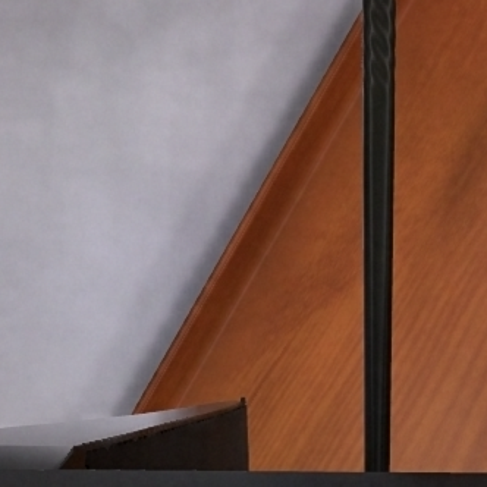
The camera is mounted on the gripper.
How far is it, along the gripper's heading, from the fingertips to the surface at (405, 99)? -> 0.092 m
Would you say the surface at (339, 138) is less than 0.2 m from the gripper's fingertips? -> yes
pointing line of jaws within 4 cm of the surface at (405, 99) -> no
